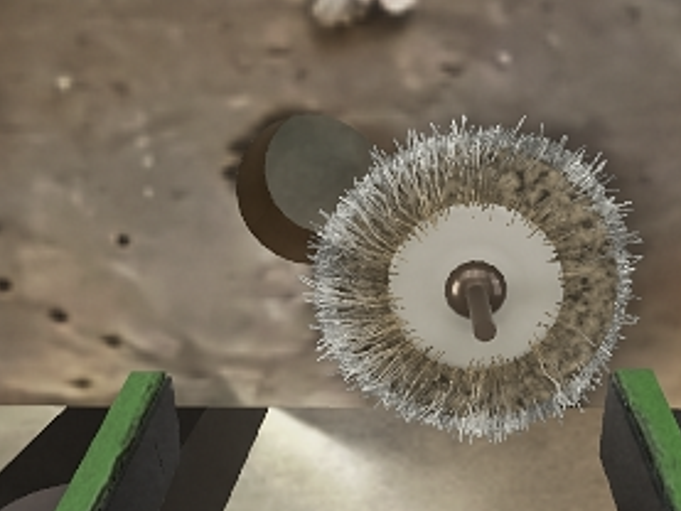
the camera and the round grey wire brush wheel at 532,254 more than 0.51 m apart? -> No.
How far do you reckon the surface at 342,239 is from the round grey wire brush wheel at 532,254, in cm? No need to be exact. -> 6
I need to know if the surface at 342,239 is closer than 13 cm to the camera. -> No.
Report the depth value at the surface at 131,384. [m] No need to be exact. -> 0.14
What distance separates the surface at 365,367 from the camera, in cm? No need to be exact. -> 23
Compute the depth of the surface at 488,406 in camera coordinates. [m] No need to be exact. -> 0.22
